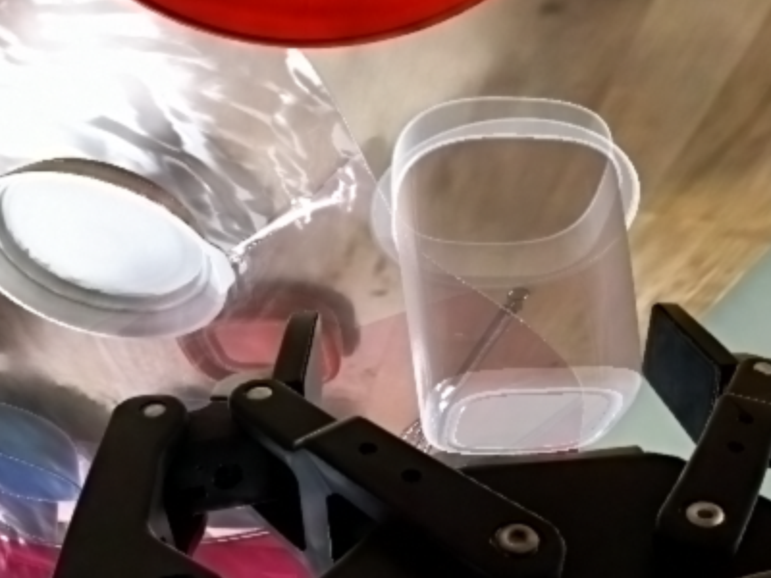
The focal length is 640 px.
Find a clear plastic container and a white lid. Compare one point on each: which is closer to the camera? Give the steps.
Clear plastic container: pixel (550, 338), depth ≈ 12.9 cm
White lid: pixel (16, 234), depth ≈ 20.2 cm
Compare the depths: 12.9 < 20.2
Closer to the camera: clear plastic container
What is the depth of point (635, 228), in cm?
21.1
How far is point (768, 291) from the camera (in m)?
0.234
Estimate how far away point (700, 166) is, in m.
0.186
